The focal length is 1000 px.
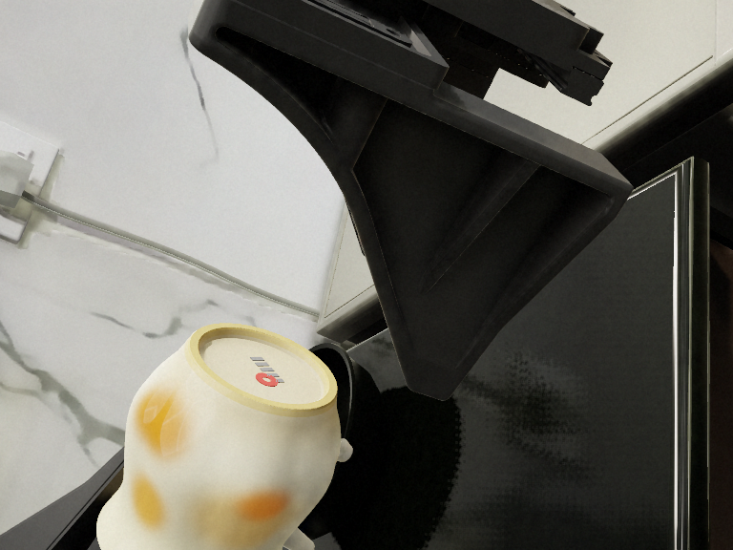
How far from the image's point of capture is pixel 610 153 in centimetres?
69.9

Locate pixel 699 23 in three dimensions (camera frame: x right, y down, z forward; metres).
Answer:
(0.217, -0.164, 0.648)

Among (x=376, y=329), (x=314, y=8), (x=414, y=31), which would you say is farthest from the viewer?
(x=376, y=329)

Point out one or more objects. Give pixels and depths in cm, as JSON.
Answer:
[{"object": "cream cup", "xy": [220, 475], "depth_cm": 27.8}]

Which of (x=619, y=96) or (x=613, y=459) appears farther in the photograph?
(x=619, y=96)

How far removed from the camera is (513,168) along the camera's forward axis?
218 mm

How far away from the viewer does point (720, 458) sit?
57.3 centimetres

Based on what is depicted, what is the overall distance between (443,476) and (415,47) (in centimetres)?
51.0

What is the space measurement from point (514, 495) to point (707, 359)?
0.489ft

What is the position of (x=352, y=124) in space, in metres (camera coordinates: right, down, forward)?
(-0.003, -0.031, 0.207)

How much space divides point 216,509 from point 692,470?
293 millimetres

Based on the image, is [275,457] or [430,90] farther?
[275,457]

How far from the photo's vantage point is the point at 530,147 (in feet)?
0.69

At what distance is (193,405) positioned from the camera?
11.08 inches

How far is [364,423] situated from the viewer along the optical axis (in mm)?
748

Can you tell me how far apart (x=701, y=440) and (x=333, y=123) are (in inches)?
14.17

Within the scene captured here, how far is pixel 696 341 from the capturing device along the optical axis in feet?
1.73

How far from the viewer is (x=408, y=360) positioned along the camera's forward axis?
10.08 inches
